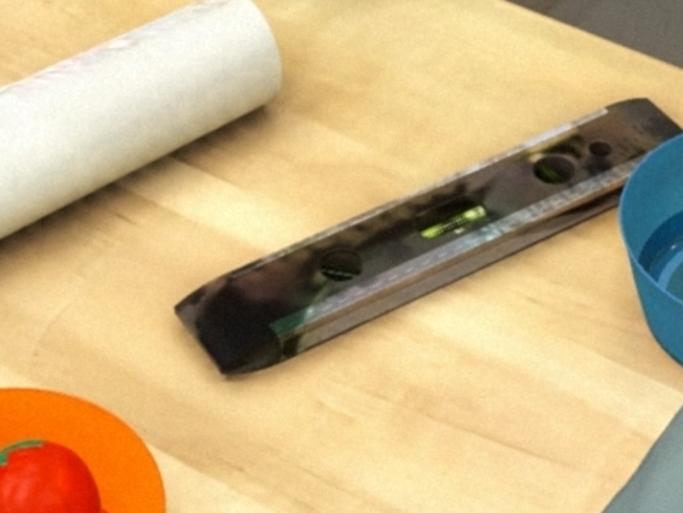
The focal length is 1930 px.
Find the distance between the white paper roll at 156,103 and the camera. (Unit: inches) 31.9 in
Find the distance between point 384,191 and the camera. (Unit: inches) 32.4 in
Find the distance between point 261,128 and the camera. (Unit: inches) 33.8 in
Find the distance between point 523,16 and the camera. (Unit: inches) 35.7 in
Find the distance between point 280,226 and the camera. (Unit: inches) 31.9 in
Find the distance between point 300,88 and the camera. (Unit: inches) 34.5 in
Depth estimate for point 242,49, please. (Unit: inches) 32.5 in
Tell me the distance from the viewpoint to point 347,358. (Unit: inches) 29.7 in
